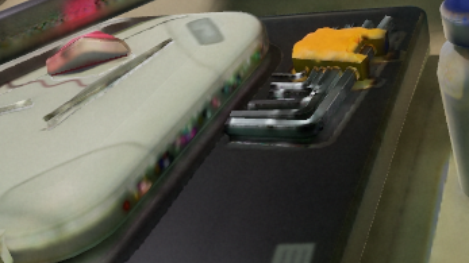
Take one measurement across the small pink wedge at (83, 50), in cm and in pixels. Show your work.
Actual size ≈ 4.1 cm
Edges: (46, 61), (123, 40)
Size in pixels = √((123 − 46)² + (61 − 40)²) = 80 px
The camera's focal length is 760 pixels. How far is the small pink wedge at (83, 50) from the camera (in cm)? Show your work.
Distance from the camera = focal length × actual size ÷ size in pixels = 760 × 4.1 ÷ 80 = 38.9 cm
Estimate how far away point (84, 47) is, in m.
0.40
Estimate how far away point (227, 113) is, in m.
0.38
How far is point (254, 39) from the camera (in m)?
0.41
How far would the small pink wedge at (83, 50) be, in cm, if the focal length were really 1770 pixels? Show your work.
Distance from the camera = focal length × actual size ÷ size in pixels = 1770 × 4.1 ÷ 80 = 90.7 cm
